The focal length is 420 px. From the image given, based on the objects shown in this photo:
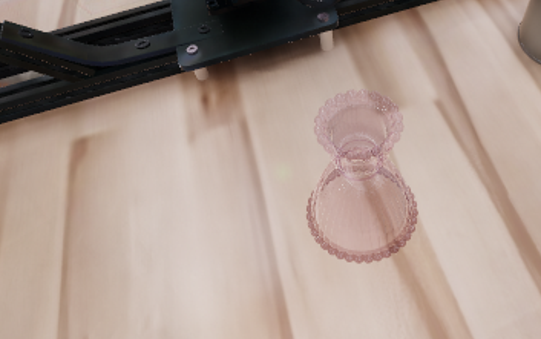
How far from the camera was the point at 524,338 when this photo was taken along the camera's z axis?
0.671 ft

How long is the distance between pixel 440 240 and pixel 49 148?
29.9cm

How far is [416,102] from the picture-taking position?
0.302 meters

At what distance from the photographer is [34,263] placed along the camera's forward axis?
293 millimetres

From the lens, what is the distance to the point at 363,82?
0.323 metres

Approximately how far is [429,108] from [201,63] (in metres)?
0.174

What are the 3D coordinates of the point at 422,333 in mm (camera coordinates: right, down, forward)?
(83, 89, 217)

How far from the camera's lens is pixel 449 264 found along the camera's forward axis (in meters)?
0.233

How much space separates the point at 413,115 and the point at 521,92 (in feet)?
0.256

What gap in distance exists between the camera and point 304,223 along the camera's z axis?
0.878ft

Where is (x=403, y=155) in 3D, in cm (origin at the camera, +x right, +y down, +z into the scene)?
(9.2, -0.8, 28.0)

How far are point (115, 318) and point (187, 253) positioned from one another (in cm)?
5.6

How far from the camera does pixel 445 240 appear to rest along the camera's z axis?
0.794ft

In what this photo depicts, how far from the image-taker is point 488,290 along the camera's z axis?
0.221 metres

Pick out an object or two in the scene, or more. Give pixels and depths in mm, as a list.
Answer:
- pink glass candlestick holder (357, 180): 208 mm
